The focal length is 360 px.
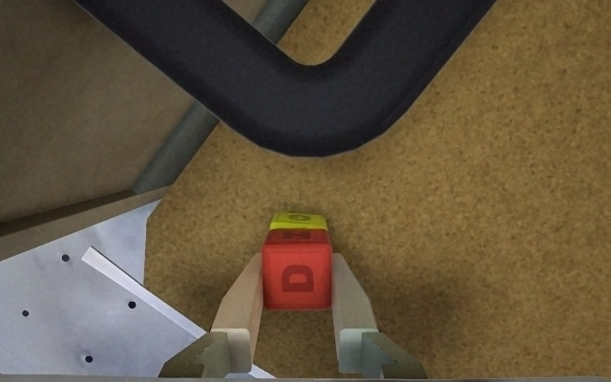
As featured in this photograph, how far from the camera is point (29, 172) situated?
12.9 cm

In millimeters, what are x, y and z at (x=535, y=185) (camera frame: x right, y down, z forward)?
(153, -4, 243)

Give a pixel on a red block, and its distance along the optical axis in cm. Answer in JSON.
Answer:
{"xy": [292, 269], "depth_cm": 17.5}

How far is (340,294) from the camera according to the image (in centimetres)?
15.7

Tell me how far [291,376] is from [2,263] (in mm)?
427

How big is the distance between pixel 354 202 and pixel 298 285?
0.086 m

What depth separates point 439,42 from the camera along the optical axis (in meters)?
0.081

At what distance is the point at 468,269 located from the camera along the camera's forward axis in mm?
251

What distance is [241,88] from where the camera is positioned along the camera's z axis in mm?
82

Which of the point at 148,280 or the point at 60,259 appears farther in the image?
the point at 60,259

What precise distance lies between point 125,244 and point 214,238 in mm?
270

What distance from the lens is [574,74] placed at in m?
0.233

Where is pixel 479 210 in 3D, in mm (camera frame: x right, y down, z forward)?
(117, 13, 245)

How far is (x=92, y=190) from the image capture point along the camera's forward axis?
18.5 centimetres

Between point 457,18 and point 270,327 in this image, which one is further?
point 270,327

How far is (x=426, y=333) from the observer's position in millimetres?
257

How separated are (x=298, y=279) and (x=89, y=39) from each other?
12.6 cm

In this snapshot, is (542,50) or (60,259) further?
(60,259)
